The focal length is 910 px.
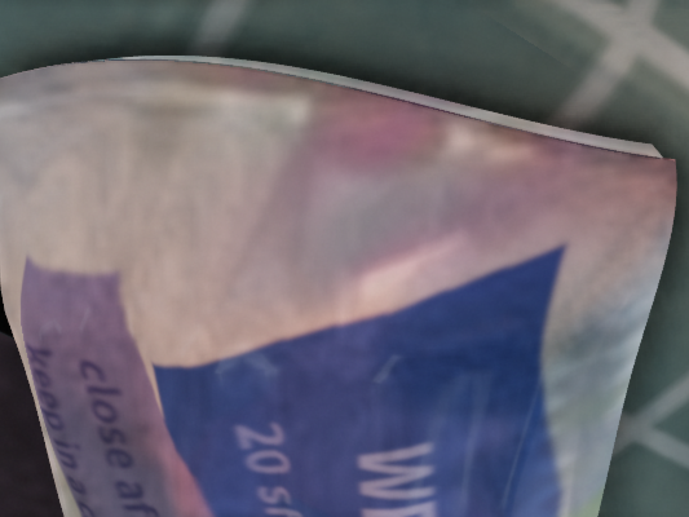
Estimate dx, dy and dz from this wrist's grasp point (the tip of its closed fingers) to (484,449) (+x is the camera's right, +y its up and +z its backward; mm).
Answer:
(17, -9, 1)

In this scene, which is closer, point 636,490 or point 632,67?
point 632,67

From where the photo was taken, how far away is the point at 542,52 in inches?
3.86

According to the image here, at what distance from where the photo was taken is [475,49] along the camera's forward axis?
0.326 ft

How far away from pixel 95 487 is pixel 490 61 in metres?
0.07

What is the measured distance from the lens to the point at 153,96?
0.326ft

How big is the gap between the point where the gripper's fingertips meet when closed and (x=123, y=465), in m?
0.03

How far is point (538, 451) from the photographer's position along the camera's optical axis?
0.353 feet

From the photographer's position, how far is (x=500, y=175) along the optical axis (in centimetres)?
9.8

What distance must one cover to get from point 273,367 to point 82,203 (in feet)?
0.09

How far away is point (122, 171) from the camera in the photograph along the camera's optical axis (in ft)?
0.33

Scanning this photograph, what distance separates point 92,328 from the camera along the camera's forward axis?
9.8cm

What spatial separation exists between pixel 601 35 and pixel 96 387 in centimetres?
6.8

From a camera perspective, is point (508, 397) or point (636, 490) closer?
point (508, 397)

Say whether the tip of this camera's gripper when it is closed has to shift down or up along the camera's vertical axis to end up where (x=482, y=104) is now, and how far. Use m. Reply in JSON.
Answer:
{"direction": "up", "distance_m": 0.031}

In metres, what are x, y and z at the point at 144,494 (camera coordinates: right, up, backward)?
(-0.025, -0.029, -0.111)

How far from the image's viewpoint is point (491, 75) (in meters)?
0.10

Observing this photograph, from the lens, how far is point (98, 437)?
10.7 centimetres

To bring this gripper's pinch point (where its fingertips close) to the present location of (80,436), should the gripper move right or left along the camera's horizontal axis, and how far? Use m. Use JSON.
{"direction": "left", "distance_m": 0.030}

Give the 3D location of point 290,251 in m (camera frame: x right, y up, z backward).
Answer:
(-0.006, 0.001, -0.096)

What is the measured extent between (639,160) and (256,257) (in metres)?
0.04

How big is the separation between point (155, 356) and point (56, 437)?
2.1cm

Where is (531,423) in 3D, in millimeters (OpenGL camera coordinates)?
(22, -19, -104)

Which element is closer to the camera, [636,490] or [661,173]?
[661,173]
